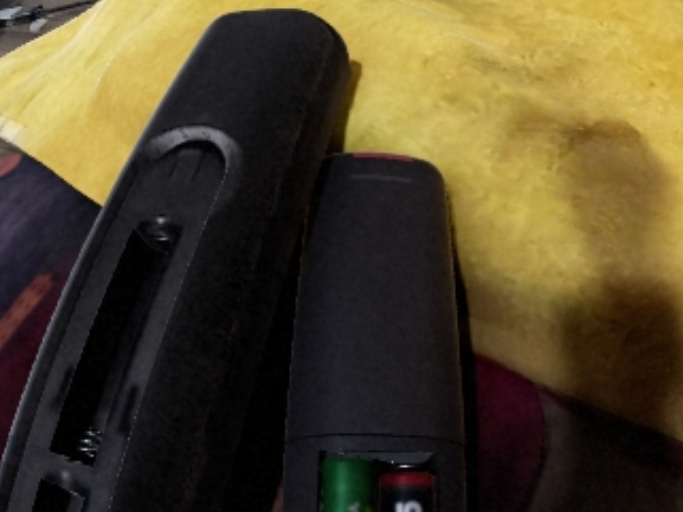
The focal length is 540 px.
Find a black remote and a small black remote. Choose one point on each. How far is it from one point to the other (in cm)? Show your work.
Black remote: pixel (190, 205), depth: about 10.4 cm
Small black remote: pixel (377, 270), depth: about 11.3 cm
Gap in the image plane: about 4.0 cm
Depth gap = 11.3 - 10.4 = 0.9 cm
Straight-line distance = sqrt(gap in the image plane^2 + depth gap^2) = sqrt(4.0^2 + 0.9^2) = 4.1 cm
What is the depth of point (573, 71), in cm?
17.1
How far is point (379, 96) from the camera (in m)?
0.145
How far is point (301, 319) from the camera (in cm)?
11.1
